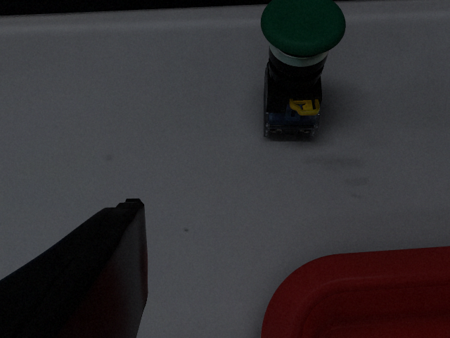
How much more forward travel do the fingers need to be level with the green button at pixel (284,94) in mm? 146
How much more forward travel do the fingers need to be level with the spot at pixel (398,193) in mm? 137
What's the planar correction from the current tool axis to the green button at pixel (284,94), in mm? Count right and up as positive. (11, -14)
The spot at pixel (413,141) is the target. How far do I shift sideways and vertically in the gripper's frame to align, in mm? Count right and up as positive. (85, -46)
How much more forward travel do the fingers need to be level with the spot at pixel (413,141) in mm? 162
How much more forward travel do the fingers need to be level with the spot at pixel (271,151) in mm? 159
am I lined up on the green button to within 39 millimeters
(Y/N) Y
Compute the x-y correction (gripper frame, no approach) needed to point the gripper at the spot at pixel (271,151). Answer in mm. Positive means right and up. (7, -51)
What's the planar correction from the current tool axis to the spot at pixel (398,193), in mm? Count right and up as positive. (71, -65)
